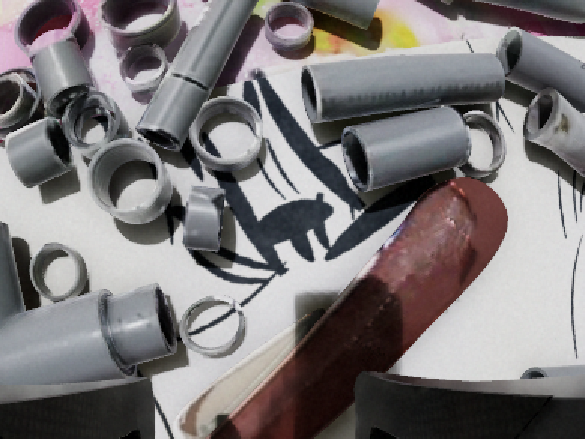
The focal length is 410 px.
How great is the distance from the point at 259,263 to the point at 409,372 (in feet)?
0.26

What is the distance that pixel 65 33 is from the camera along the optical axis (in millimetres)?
141

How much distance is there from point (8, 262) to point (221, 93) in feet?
0.36

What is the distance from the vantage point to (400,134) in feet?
0.47

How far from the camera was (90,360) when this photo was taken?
0.369ft

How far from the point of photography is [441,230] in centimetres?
15.2

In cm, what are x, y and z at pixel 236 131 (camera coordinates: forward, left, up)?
(16.3, 2.3, 3.6)

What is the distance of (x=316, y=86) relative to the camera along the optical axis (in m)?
0.14

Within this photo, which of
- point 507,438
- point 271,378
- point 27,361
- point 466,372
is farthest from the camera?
point 466,372

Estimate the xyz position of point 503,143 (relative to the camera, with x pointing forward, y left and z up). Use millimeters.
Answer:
(170, -99, 35)

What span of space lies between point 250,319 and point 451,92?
0.409 ft

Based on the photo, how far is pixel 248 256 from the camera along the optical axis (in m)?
0.16

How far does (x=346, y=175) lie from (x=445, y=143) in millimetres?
43

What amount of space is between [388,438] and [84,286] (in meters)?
0.13

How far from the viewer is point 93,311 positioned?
0.383 feet

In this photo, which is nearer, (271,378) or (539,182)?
(271,378)

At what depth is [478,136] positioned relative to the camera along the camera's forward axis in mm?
178

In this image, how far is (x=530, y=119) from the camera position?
0.18 meters

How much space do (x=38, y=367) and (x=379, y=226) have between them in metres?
0.14

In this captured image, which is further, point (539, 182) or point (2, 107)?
point (539, 182)

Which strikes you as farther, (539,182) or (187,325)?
(539,182)

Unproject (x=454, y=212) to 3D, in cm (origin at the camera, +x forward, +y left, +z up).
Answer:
(15.5, -6.5, 0.3)

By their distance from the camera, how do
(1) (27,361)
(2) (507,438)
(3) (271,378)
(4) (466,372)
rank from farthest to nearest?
1. (4) (466,372)
2. (3) (271,378)
3. (1) (27,361)
4. (2) (507,438)
